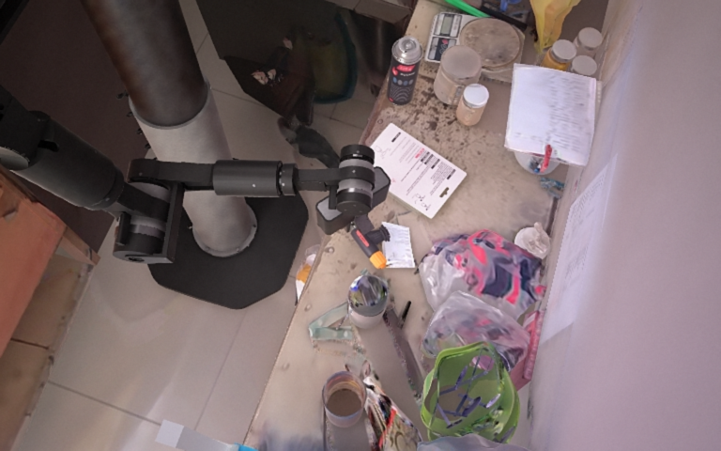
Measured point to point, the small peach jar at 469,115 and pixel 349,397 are 65cm apart.
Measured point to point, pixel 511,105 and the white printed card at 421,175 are 23cm apart.
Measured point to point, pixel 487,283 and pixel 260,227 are 106cm apart.
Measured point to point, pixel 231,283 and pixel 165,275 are 22cm apart.
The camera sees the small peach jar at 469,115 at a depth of 136cm.
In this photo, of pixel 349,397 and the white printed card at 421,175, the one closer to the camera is pixel 349,397.
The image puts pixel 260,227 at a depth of 212cm.
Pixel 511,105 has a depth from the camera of 127cm.
